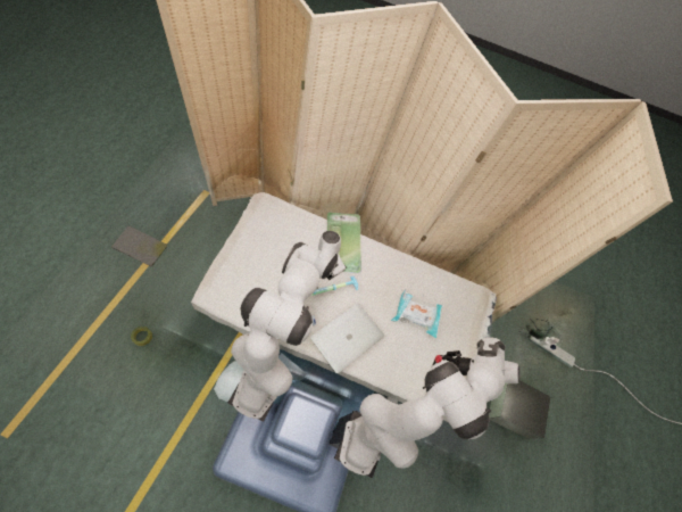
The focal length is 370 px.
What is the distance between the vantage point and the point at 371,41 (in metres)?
1.460

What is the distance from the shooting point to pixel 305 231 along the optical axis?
200.6 centimetres

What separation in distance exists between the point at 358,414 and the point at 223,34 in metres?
1.839

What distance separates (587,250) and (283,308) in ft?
3.899

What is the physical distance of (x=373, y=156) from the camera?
216.5 centimetres

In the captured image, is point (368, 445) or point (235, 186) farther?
point (235, 186)

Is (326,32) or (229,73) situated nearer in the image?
(326,32)

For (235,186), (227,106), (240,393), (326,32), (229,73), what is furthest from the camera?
(235,186)

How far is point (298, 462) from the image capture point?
1.533 metres

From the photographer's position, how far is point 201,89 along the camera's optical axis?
192.9 centimetres

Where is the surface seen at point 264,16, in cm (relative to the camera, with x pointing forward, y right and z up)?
(162.0, -33.7, 105.0)

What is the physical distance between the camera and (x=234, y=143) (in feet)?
7.657

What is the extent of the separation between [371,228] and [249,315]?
1.637 meters

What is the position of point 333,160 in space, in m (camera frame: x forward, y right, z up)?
(2.025, -0.041, 0.521)

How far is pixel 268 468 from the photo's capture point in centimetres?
183.7

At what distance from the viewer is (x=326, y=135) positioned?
1821 mm

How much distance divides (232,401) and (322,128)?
1.290 meters
